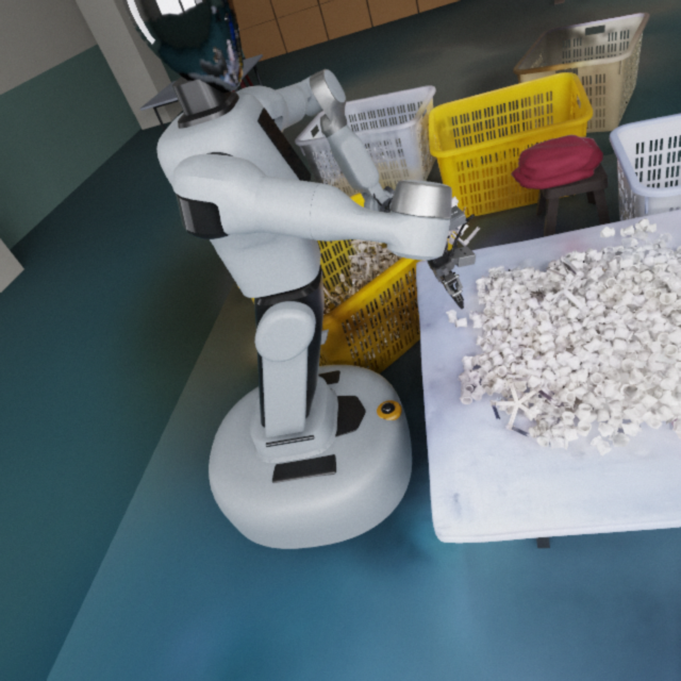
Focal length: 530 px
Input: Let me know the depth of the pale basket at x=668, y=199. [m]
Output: From the lens, the pale basket at x=668, y=199 is about 1.71 metres away.
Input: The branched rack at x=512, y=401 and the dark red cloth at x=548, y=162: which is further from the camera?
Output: Between the dark red cloth at x=548, y=162 and the branched rack at x=512, y=401, the one that lies farther from the camera is the dark red cloth.
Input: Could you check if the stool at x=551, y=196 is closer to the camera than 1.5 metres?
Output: Nope
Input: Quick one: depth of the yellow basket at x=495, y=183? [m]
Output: Measured from the camera, the yellow basket at x=495, y=183 is 2.51 metres away.
